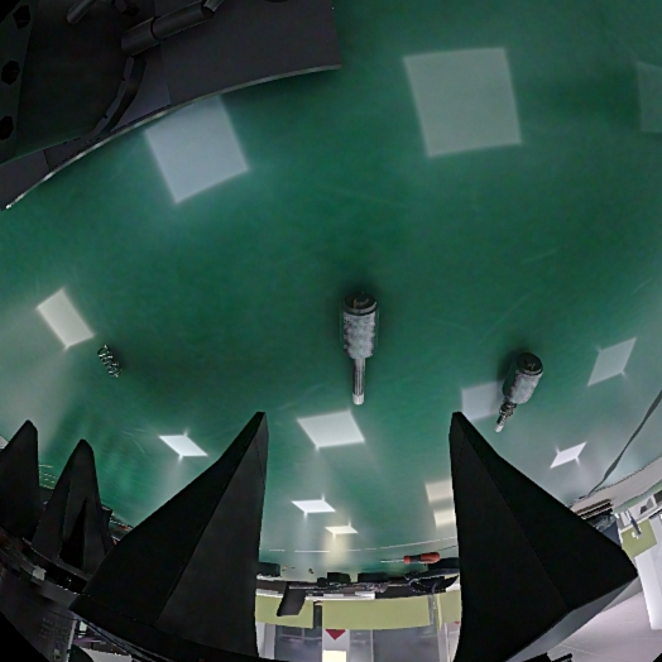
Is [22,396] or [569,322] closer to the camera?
[569,322]

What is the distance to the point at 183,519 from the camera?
5.8cm

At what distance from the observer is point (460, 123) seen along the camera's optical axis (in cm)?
11.1

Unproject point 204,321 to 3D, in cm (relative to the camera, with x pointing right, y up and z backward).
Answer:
(-8.1, 0.5, -18.9)

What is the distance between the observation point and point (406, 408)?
0.776 ft

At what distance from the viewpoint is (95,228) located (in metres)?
0.148

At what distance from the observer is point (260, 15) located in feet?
0.217

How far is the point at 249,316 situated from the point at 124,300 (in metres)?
0.092

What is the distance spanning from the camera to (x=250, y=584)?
0.255 ft

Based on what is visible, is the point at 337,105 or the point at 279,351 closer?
the point at 337,105

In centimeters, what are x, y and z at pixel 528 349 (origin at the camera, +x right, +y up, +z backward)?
(14.0, -1.4, -19.4)

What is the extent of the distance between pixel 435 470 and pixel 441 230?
269 millimetres

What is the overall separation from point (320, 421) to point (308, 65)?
23.6 centimetres

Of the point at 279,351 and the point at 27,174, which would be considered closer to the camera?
the point at 27,174

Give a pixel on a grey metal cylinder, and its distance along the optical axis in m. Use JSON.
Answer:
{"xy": [363, 332], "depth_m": 0.162}

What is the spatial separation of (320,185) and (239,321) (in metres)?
0.096

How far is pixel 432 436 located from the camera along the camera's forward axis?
264 millimetres

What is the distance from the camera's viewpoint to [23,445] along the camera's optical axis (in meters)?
0.138
